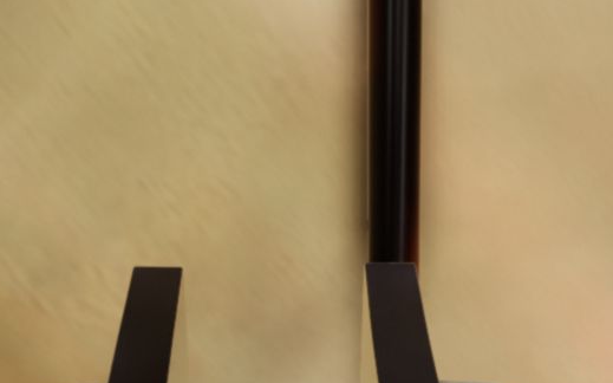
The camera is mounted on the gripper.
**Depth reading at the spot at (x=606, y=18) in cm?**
20.7 centimeters

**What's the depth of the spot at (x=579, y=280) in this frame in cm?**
22.3 centimeters

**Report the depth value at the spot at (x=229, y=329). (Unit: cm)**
22.4 centimeters

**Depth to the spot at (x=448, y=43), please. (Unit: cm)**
20.7 centimeters

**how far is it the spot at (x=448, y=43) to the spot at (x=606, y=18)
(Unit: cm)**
3.0 centimeters

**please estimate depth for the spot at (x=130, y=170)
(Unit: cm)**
21.2 centimeters

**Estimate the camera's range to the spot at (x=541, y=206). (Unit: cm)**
21.8 centimeters

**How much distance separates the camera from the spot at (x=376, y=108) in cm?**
20.2 centimeters

